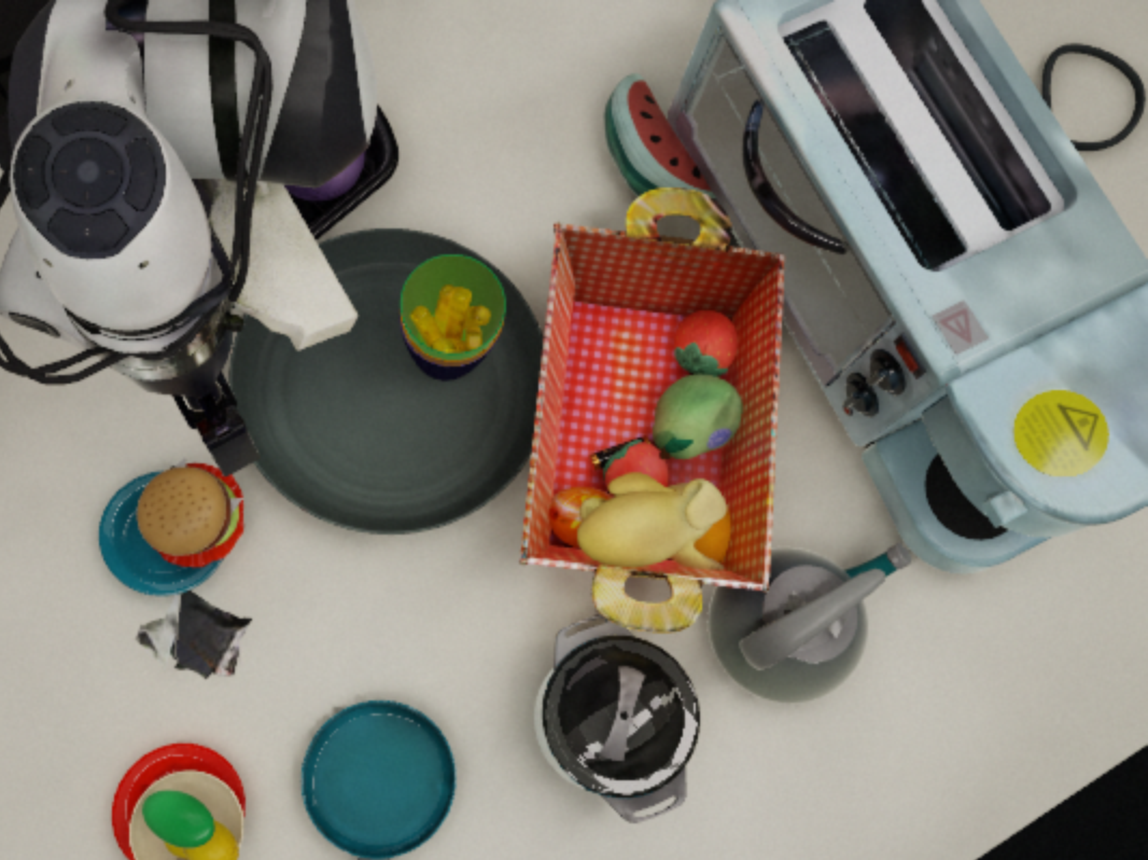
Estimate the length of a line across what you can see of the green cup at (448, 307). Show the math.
Physical size ~ 7.8 cm
Edges: (401, 307), (505, 307)
Size in the image = 505 - 401 = 104 px
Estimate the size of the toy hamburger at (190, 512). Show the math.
Physical size ~ 8.0 cm
Edges: (135, 512), (242, 512)
Size in the image = 242 - 135 = 107 px
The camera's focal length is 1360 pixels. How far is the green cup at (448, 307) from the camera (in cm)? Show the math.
Distance = focal length * physical size / size in the image = 1360 * 7.8 / 104 = 102.0 cm
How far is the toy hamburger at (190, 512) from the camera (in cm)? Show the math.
Distance = focal length * physical size / size in the image = 1360 * 8.0 / 107 = 101.7 cm
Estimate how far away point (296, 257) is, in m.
0.80
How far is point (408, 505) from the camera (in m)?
1.07
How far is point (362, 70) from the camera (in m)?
0.69
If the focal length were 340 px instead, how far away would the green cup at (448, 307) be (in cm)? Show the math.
Distance = focal length * physical size / size in the image = 340 * 7.8 / 104 = 25.5 cm
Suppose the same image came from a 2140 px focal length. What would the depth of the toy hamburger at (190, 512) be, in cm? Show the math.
Distance = focal length * physical size / size in the image = 2140 * 8.0 / 107 = 160.0 cm
